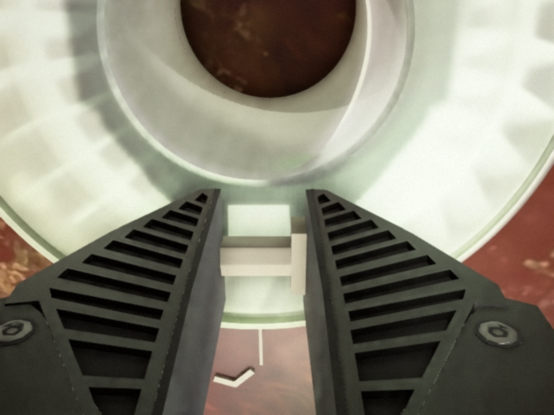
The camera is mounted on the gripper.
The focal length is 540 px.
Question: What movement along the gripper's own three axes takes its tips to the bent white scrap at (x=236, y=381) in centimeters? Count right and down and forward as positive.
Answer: [-1.7, 12.6, 10.3]

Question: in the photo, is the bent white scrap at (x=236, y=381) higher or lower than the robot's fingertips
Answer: lower

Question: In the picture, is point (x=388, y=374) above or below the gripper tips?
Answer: below

